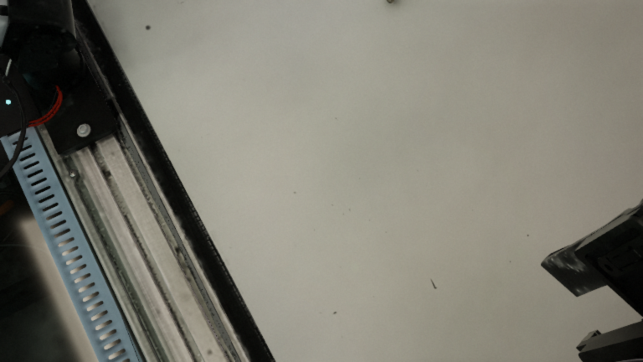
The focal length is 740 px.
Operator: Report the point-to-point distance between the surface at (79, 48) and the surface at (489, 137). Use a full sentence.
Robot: The distance from the surface at (79, 48) to the surface at (489, 137) is 475 millimetres.
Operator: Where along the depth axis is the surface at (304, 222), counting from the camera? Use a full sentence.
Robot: The depth of the surface at (304, 222) is 775 millimetres.
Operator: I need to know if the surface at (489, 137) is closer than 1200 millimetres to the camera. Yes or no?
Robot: yes
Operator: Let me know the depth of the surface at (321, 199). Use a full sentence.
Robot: The surface at (321, 199) is at a depth of 785 millimetres.
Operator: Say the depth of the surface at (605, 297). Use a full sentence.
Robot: The range from the camera to the surface at (605, 297) is 754 millimetres.
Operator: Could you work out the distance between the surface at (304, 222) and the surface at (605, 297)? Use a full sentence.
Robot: As the crow flies, the surface at (304, 222) to the surface at (605, 297) is 319 millimetres.
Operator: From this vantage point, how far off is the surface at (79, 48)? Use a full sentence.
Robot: The distance from the camera to the surface at (79, 48) comes out to 839 millimetres.
